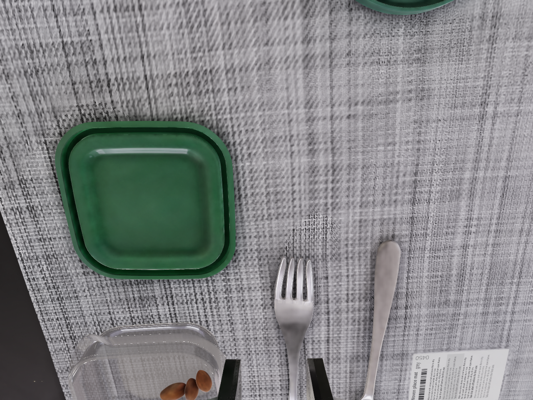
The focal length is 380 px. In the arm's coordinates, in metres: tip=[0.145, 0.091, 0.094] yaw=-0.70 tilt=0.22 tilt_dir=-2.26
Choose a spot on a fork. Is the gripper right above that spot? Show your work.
Fork: pixel (294, 314)
Going straight down, the gripper lands at: (272, 301)
Gap right in the image: about 0.014 m
Gap up in the image: about -0.007 m
Image right, in the arm's axes = (cos(yaw), sin(yaw)) = (cos(-0.70), sin(-0.70)) = (0.765, -0.644)
Image up, in the arm's axes = (-sin(yaw), cos(yaw)) = (0.644, 0.765)
Move = gap right * image right + gap up * image up = 0.014 * (0.765, -0.644) + (-0.007) * (0.644, 0.765) = (0.006, -0.014) m
Target = tip + move = (0.145, 0.091) + (0.006, -0.014) = (0.151, 0.077) m
Length of the move = sqrt(0.006^2 + (-0.014)^2) = 0.015 m
Lined up (within 0.02 m)? 0.015 < 0.02, so yes
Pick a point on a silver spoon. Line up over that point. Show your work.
Silver spoon: pixel (389, 274)
Going straight down, the gripper lands at: (272, 301)
Gap right in the image: about 0.068 m
Gap up in the image: about 0.022 m
Image right, in the arm's axes = (cos(yaw), sin(yaw)) = (cos(-0.70), sin(-0.70)) = (0.765, -0.644)
Image up, in the arm's axes = (-sin(yaw), cos(yaw)) = (0.644, 0.765)
Move = gap right * image right + gap up * image up = 0.068 * (0.765, -0.644) + 0.022 * (0.644, 0.765) = (0.066, -0.027) m
Target = tip + move = (0.145, 0.091) + (0.066, -0.027) = (0.211, 0.064) m
Length of the move = sqrt(0.066^2 + (-0.027)^2) = 0.071 m
Lined up already (within 0.02 m)? 0.071 >= 0.02, so no
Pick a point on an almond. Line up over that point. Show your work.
Almond: pixel (203, 379)
Going straight down, the gripper lands at: (272, 301)
Gap right in the image: about -0.044 m
Gap up in the image: about -0.053 m
Image right, in the arm's axes = (cos(yaw), sin(yaw)) = (cos(-0.70), sin(-0.70)) = (0.765, -0.644)
Image up, in the arm's axes = (-sin(yaw), cos(yaw)) = (0.644, 0.765)
Move = gap right * image right + gap up * image up = -0.044 * (0.765, -0.644) + (-0.053) * (0.644, 0.765) = (-0.068, -0.012) m
Target = tip + move = (0.145, 0.091) + (-0.068, -0.012) = (0.077, 0.079) m
Length of the move = sqrt((-0.068)^2 + (-0.012)^2) = 0.069 m
Lined up already (within 0.02 m)? 0.069 >= 0.02, so no
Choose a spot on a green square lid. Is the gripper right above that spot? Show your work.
Green square lid: pixel (163, 197)
Going straight down, the gripper lands at: (272, 301)
Gap right in the image: about -0.059 m
Gap up in the image: about 0.070 m
Image right, in the arm's axes = (cos(yaw), sin(yaw)) = (cos(-0.70), sin(-0.70)) = (0.765, -0.644)
Image up, in the arm's axes = (-sin(yaw), cos(yaw)) = (0.644, 0.765)
Move = gap right * image right + gap up * image up = -0.059 * (0.765, -0.644) + 0.070 * (0.644, 0.765) = (0.000, 0.092) m
Target = tip + move = (0.145, 0.091) + (0.000, 0.092) = (0.145, 0.183) m
Length of the move = sqrt(0.000^2 + 0.092^2) = 0.092 m
Lined up (within 0.02 m)? 0.092 >= 0.02, so no
